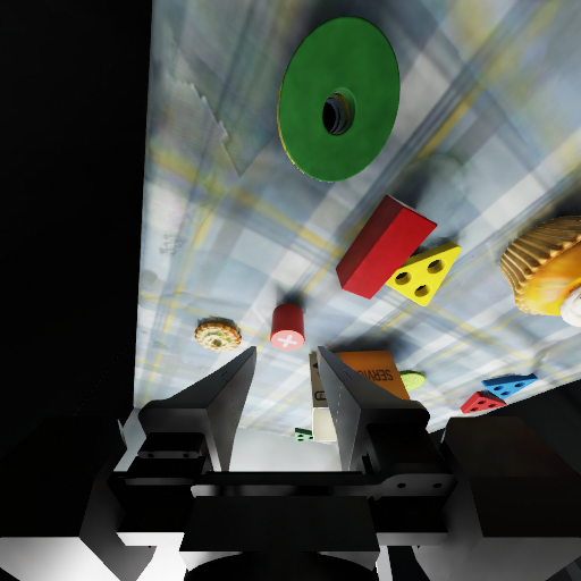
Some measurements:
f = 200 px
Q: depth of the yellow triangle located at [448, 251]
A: 0.137 metres
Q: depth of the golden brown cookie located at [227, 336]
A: 0.194 metres
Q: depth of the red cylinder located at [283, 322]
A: 0.160 metres
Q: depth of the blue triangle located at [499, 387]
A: 0.258 metres
